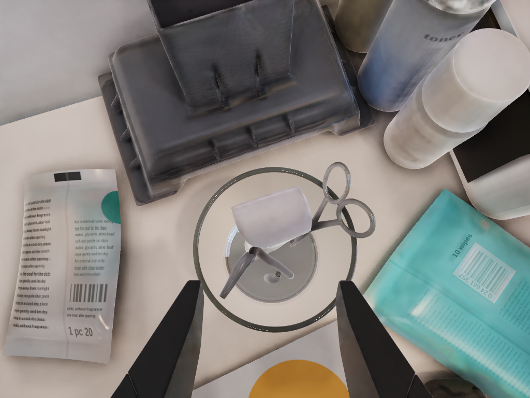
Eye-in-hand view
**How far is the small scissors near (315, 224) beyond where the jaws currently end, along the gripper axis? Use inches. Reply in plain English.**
The approach-axis offset between the TCP and the small scissors is 2.8 in.

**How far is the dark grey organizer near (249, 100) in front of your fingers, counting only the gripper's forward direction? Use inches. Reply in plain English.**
Moving straight along its axis, the tool tip reaches the level of the dark grey organizer near (249, 100) after 5.9 in.

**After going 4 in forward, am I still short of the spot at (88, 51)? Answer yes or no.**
yes

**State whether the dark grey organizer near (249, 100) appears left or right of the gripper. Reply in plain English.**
Measured against the claw, the dark grey organizer near (249, 100) lies left.

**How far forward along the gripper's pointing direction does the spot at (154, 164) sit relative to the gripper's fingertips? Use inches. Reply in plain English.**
Moving straight along its axis, the tool tip reaches the level of the spot at (154, 164) after 4.9 in.

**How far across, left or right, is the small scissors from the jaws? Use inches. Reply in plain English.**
I need to move sideways to line up with the small scissors, and the move is 1.0 in right.

